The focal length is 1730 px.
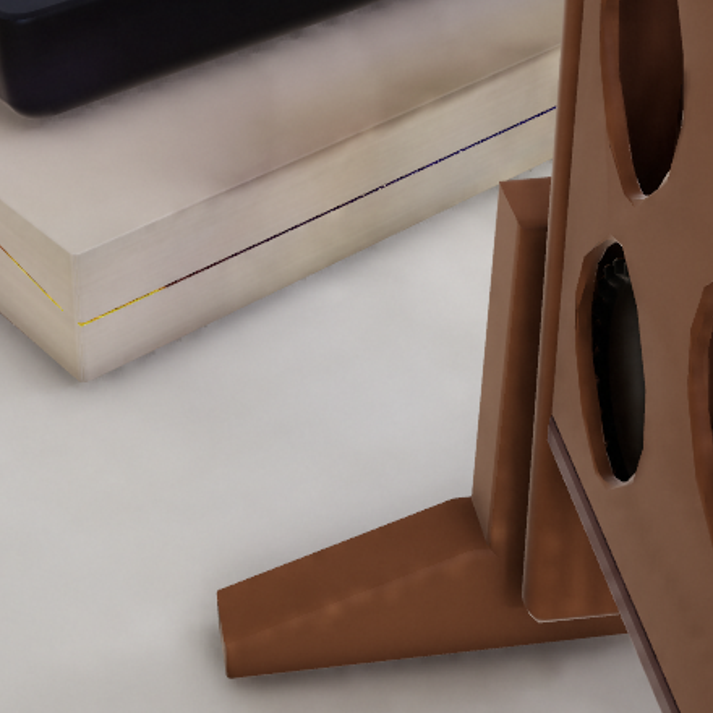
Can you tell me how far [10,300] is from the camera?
312 mm

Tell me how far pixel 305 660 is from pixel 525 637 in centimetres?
3.2

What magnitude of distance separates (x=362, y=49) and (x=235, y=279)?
5.9 cm

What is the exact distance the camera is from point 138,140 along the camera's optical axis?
314mm

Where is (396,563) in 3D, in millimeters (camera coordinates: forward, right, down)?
(245, 5, 29)

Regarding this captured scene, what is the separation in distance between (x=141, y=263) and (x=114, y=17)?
0.050m

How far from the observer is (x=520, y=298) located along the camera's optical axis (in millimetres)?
217

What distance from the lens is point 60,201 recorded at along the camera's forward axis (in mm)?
297

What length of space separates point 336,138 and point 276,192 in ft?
0.051

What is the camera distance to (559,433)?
21.9 cm

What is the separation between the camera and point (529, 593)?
242 millimetres

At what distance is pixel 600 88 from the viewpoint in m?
0.185

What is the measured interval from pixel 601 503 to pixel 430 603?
5.0 centimetres

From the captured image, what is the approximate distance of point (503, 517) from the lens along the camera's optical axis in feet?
0.784

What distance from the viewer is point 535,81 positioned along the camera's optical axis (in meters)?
0.345

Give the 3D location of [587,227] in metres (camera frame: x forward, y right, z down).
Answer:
(0.196, 0.026, -0.015)

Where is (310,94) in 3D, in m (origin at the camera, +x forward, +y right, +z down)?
(0.328, -0.009, -0.050)
